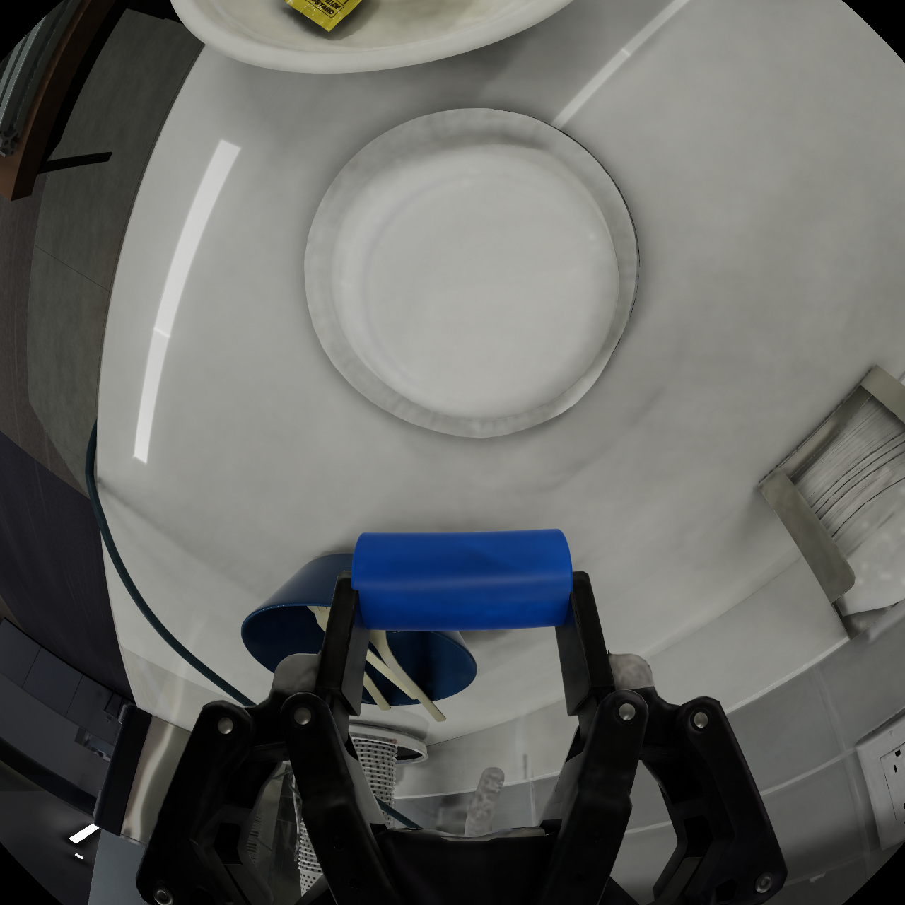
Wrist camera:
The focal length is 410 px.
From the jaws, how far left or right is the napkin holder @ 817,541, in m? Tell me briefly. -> Probably 0.225 metres to the right.
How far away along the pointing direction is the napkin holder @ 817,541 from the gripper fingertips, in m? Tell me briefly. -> About 0.038 metres, forward only.
